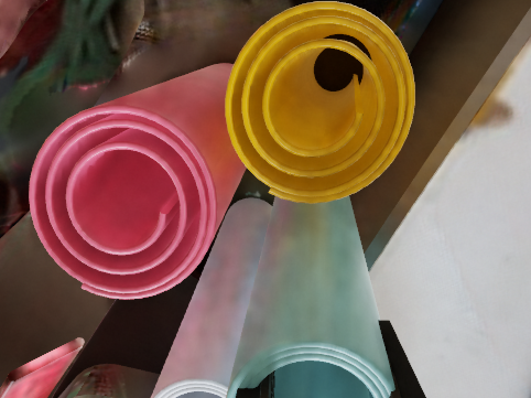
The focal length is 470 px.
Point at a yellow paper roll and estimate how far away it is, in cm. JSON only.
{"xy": [279, 105], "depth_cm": 16.8}
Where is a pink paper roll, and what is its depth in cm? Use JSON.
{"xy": [114, 194], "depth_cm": 17.6}
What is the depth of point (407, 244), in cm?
23.0
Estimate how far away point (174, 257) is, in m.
0.167
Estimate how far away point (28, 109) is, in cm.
26.5
